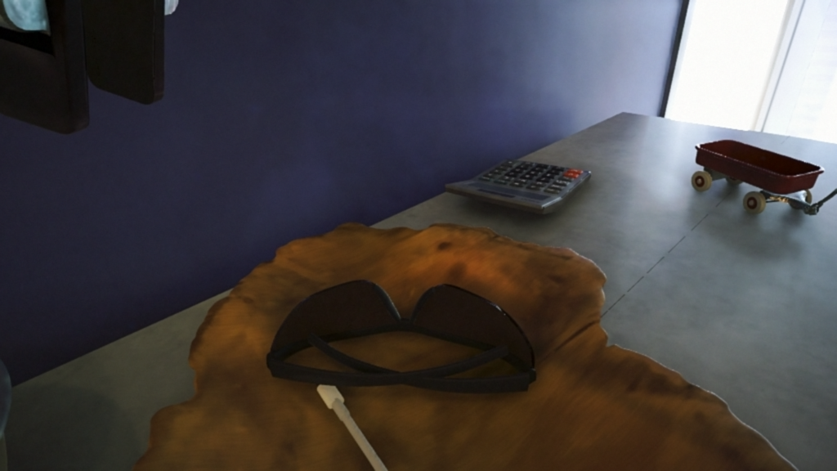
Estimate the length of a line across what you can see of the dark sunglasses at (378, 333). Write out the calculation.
Physical span ~ 12.9 cm
Endpoints: (279, 328), (530, 343)
Span in the image = sqrt((530 - 279)**2 + (343 - 328)**2) = 251 px
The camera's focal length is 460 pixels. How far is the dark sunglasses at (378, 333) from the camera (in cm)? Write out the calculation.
Depth = focal length * physical span / span in the image = 460 * 12.9 / 251 = 23.6 cm
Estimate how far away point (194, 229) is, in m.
0.35
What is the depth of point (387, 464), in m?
0.21
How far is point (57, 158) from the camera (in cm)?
27.4
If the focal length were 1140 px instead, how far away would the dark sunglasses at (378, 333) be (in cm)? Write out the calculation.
Depth = focal length * physical span / span in the image = 1140 * 12.9 / 251 = 58.6 cm
